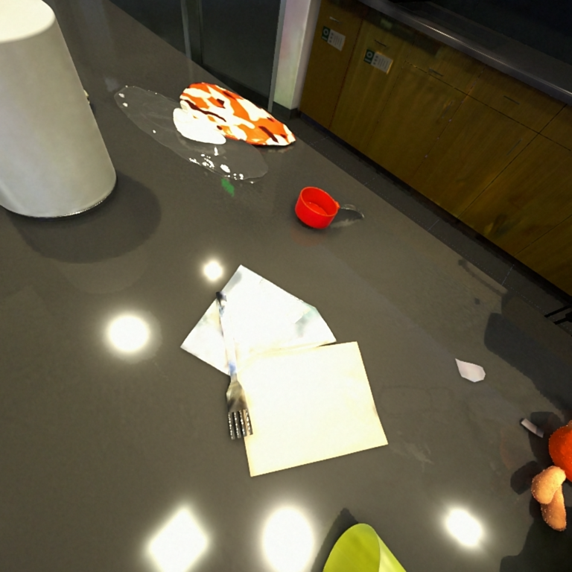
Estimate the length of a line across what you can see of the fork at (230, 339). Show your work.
Real size ≈ 15.8 cm
Opposite edges: (224, 291), (239, 411)
Size in pixels = sqrt((239 - 224)^2 + (411 - 291)^2) = 121 px
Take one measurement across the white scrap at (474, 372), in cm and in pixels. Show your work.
Real size ≈ 4.1 cm
Opposite edges: (458, 367), (484, 376)
Size in pixels = sqrt((484 - 458)^2 + (376 - 367)^2) = 28 px
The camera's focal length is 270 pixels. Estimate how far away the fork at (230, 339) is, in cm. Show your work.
Depth = focal length * real size / size in pixels = 270 * 15.8 / 121 = 35.3 cm
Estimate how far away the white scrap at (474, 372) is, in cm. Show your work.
Depth = focal length * real size / size in pixels = 270 * 4.1 / 28 = 39.5 cm
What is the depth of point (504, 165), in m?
1.661
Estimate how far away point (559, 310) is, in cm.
95.6
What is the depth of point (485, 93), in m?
1.547
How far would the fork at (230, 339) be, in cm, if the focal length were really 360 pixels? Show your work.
Depth = focal length * real size / size in pixels = 360 * 15.8 / 121 = 47.0 cm
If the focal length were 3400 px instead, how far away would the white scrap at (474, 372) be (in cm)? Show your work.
Depth = focal length * real size / size in pixels = 3400 * 4.1 / 28 = 497.9 cm
